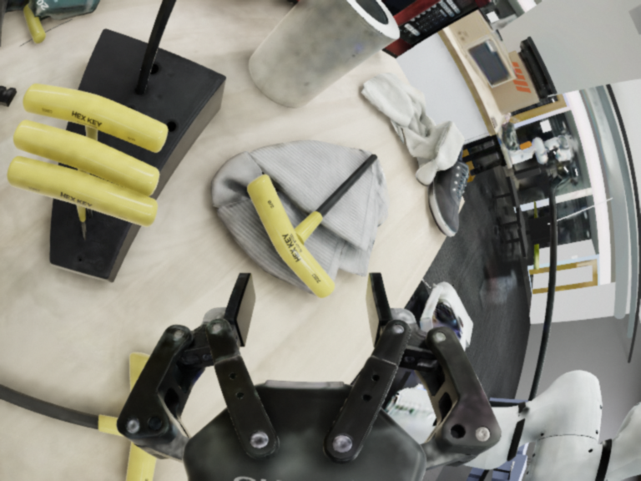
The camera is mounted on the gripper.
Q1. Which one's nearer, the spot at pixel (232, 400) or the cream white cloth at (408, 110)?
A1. spot at pixel (232, 400)

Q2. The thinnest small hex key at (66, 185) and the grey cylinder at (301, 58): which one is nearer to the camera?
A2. thinnest small hex key

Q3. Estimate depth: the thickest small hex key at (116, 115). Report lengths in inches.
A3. 3.4

